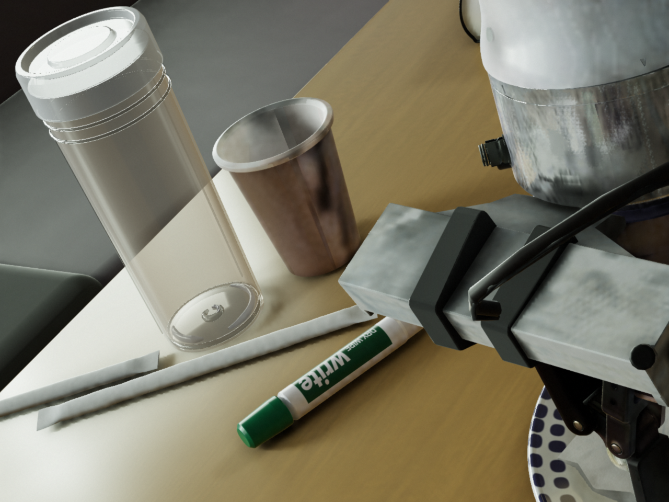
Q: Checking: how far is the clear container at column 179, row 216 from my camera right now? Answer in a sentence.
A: The camera sees the clear container at column 179, row 216 at a depth of 82.9 cm.
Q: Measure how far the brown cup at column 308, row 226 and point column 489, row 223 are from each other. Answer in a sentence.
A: A string stretched from the brown cup at column 308, row 226 to point column 489, row 223 would measure 39.1 cm.
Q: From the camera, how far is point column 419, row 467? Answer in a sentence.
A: Relative to the camera, point column 419, row 467 sits at a depth of 72.9 cm.
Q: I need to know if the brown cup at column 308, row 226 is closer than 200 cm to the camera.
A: Yes
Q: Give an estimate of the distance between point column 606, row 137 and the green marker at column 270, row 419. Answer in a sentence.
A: The 3D distance between point column 606, row 137 and the green marker at column 270, row 419 comes to 34.3 cm.
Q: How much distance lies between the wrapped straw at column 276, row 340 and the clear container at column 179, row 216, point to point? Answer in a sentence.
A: Between the wrapped straw at column 276, row 340 and the clear container at column 179, row 216, the distance is 9.2 cm.
